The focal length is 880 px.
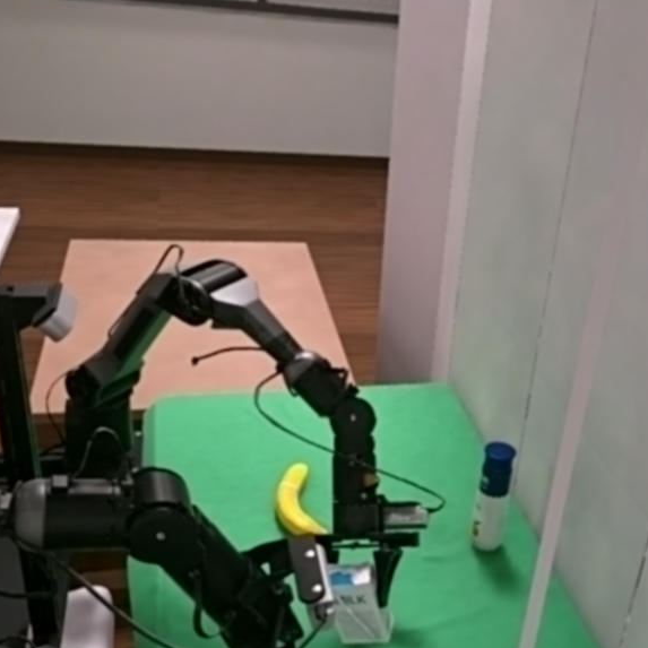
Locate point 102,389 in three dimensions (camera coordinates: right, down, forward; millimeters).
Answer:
(-310, 99, 1335)

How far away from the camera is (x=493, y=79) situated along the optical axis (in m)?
1.496

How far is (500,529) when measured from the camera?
129.9 centimetres

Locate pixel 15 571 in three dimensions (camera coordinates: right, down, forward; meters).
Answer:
(-0.410, 0.340, 1.256)

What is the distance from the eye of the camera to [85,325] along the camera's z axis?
2310mm

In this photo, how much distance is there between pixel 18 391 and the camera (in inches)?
39.66

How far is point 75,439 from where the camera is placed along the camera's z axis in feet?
4.552

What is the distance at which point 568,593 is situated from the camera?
4.046 ft

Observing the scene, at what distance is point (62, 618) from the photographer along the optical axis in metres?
1.213

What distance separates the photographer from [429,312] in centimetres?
224.6

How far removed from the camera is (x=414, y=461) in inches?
60.16
